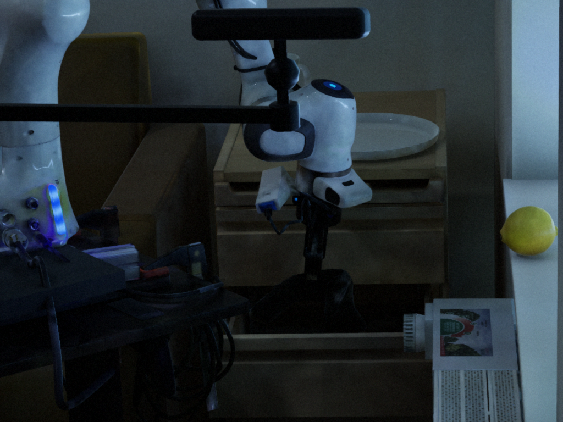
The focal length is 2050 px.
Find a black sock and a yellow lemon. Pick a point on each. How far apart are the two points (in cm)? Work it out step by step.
Black sock: pixel (335, 283), depth ≈ 331.6 cm
Yellow lemon: pixel (538, 224), depth ≈ 279.0 cm
Offset in the image plane ≈ 28.1 cm
Depth offset = 331.6 − 279.0 = 52.6 cm
Total distance = √(offset in the image plane² + depth offset²) = √(28.1² + 52.6²) = 59.6 cm
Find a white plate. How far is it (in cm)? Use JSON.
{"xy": [389, 131], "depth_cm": 363.8}
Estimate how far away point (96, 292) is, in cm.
269.2
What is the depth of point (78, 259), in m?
2.767
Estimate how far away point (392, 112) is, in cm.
379.1
